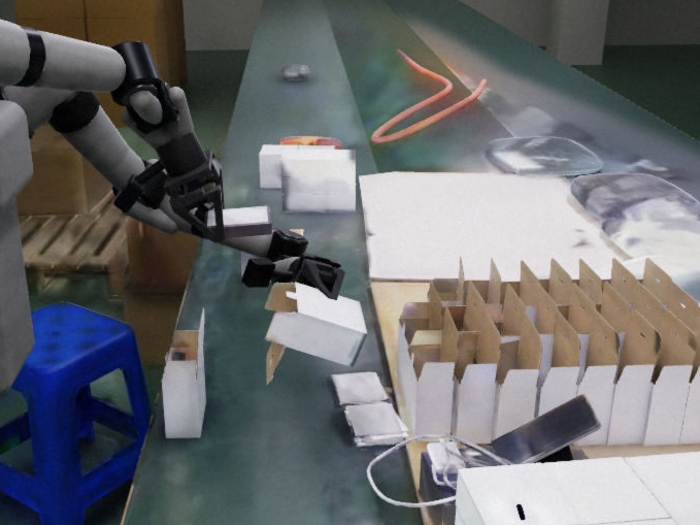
- By what amount is the blue stool at (71, 367) deeper than the point at (339, 418)?
[A] 36cm
[B] 77cm
- B
- How much distance separates the camera from the closed white box at (311, 168)?
[A] 139cm
[B] 230cm
[C] 84cm
[D] 50cm
- B
- Which lies at the greater depth: the point at (455, 256) or the point at (652, 446)?
[A] the point at (455, 256)
[B] the point at (652, 446)
- A
- Which is the far one, the point at (141, 491) or the point at (42, 488)?
[A] the point at (42, 488)
[B] the point at (141, 491)
- A
- is the point at (460, 386) closer than 72cm to the camera
[A] Yes
[B] No
- B
- I need to know if the point at (276, 398) is closer than 250cm to the camera.
[A] No
[B] Yes
- B
